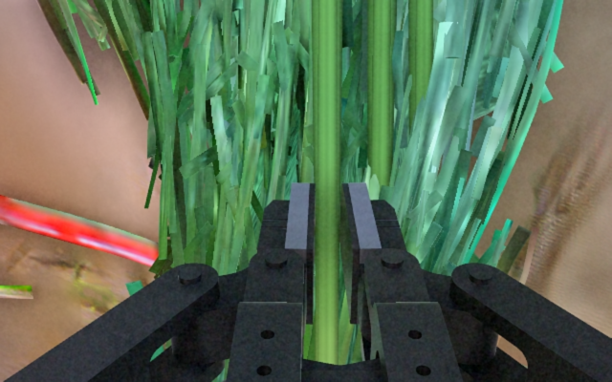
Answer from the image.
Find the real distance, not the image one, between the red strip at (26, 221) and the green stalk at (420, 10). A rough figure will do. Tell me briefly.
Around 7 in.

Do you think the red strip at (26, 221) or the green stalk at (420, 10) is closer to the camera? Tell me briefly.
The closer one is the green stalk.

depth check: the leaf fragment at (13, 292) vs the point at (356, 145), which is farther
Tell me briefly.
Farther: the leaf fragment at (13, 292)

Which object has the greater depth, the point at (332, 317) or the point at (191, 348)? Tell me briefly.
Farther: the point at (332, 317)

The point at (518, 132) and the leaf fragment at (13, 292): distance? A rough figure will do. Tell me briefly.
Around 8 in, point to point.

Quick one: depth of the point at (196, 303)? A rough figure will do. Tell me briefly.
Looks like 5 in.

